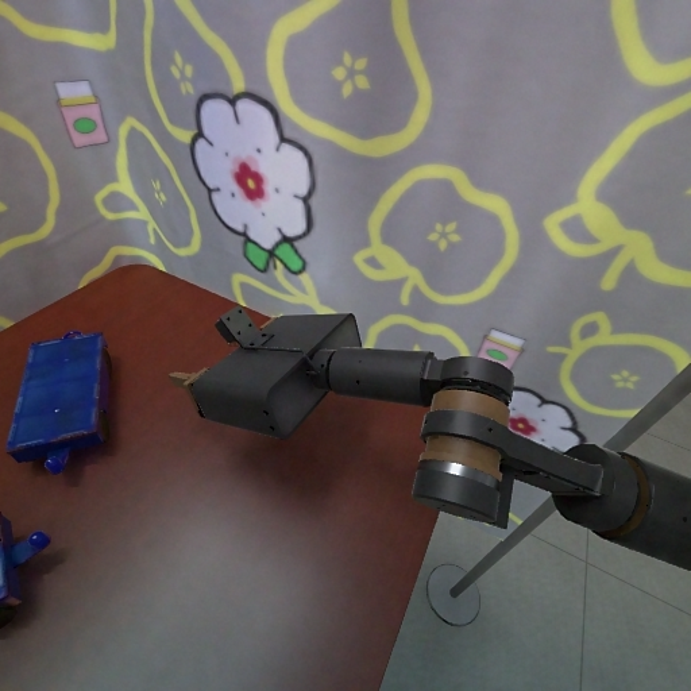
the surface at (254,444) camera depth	43.4 cm.
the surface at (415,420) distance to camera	47.7 cm.
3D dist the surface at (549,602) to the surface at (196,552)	105.4 cm.
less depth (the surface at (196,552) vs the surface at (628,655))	The surface at (196,552).
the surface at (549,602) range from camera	100.9 cm.
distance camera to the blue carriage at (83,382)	41.9 cm.
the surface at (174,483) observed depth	39.4 cm.
